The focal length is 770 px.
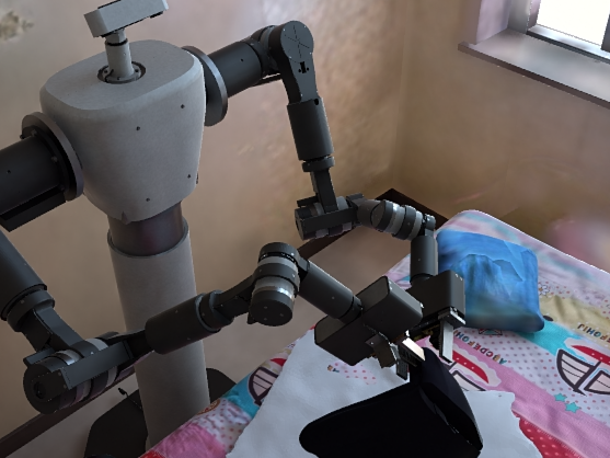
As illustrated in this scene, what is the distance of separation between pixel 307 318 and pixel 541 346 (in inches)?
38.20

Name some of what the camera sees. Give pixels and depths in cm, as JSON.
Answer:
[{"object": "folded black garment", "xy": [389, 451], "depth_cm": 122.6}]

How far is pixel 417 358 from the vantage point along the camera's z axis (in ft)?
3.836

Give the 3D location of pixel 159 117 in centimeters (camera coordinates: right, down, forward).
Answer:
(-27.0, -20.6, 140.7)

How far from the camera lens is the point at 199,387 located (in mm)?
1961

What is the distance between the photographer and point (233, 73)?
62.89 inches

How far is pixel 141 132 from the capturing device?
54.79 inches

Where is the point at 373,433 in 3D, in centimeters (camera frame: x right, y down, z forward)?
(10.7, 31.7, 120.9)

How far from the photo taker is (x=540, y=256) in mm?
2066

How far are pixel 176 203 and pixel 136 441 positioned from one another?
935mm

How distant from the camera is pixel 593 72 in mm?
2321

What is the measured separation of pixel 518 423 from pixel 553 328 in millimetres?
323

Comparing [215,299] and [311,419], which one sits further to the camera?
[311,419]

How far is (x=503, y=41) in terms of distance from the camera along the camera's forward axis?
8.168 feet

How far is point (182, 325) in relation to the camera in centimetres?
107.0

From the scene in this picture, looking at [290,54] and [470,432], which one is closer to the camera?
[470,432]

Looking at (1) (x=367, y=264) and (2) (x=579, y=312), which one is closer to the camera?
(2) (x=579, y=312)

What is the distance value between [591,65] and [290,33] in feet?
3.807
